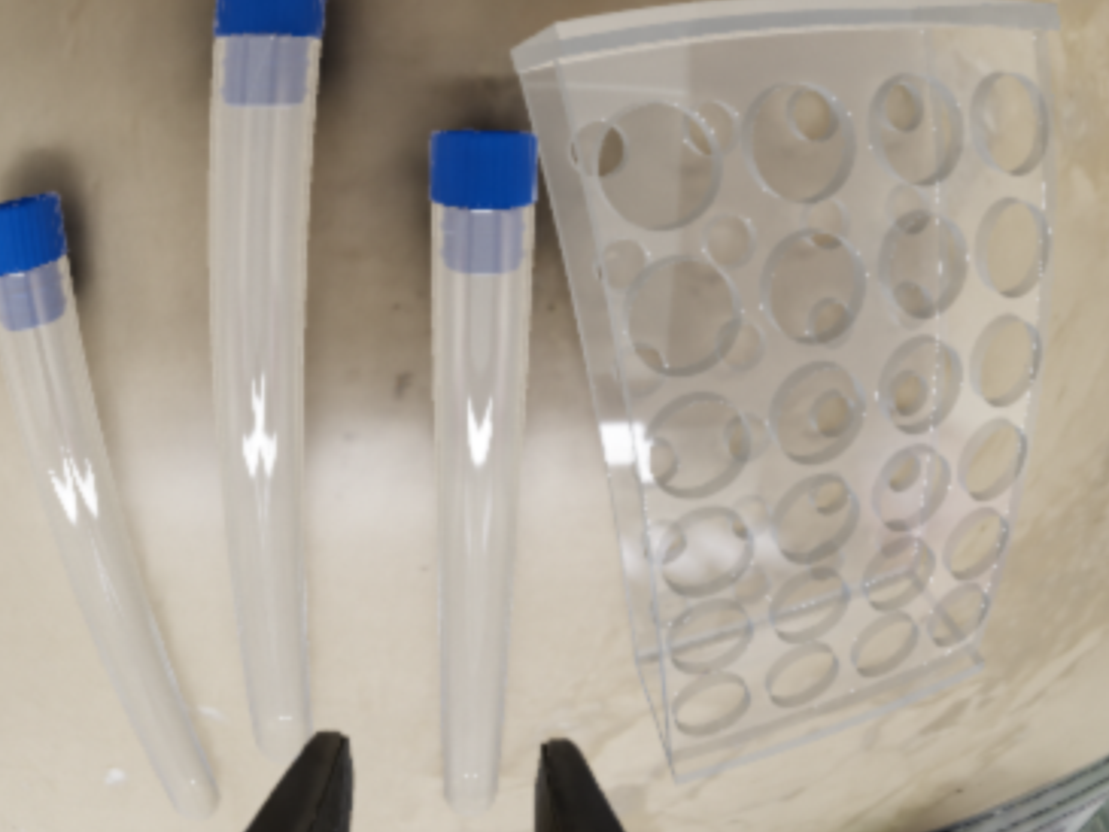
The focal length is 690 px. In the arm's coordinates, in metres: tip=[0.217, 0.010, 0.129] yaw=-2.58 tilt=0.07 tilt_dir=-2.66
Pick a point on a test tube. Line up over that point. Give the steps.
Test tube: at (487, 475)
Going straight down, the gripper lands at: (436, 570)
Gap right in the image ≈ 0.008 m
Gap up in the image ≈ 0.031 m
Image right, in the arm's axes = (cos(yaw), sin(yaw)) = (cos(-2.58), sin(-2.58)) = (-0.846, -0.533)
Image up, in the arm's axes = (-sin(yaw), cos(yaw)) = (0.533, -0.846)
Move = gap right * image right + gap up * image up = 0.008 * (-0.846, -0.533) + 0.031 * (0.533, -0.846) = (0.010, -0.030) m
New position = tip + move = (0.217, 0.010) + (0.010, -0.030) = (0.227, -0.020) m
Length of the move = sqrt(0.010^2 + (-0.030)^2) = 0.032 m
Lined up before moving (within 0.02 m)? 0.032 >= 0.02, so no
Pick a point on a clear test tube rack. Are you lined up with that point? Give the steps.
Clear test tube rack: at (736, 669)
Going straight down, the gripper lands at: (436, 570)
Gap right in the image ≈ 0.052 m
Gap up in the image ≈ 0.002 m
Image right, in the arm's axes = (cos(yaw), sin(yaw)) = (cos(-2.58), sin(-2.58)) = (-0.846, -0.533)
Image up, in the arm's axes = (-sin(yaw), cos(yaw)) = (0.533, -0.846)
Move = gap right * image right + gap up * image up = 0.052 * (-0.846, -0.533) + 0.002 * (0.533, -0.846) = (-0.043, -0.029) m
New position = tip + move = (0.217, 0.010) + (-0.043, -0.029) = (0.174, -0.019) m
Length of the move = sqrt((-0.043)^2 + (-0.029)^2) = 0.052 m
Lined up (within 0.02 m)? 0.052 >= 0.02, so no
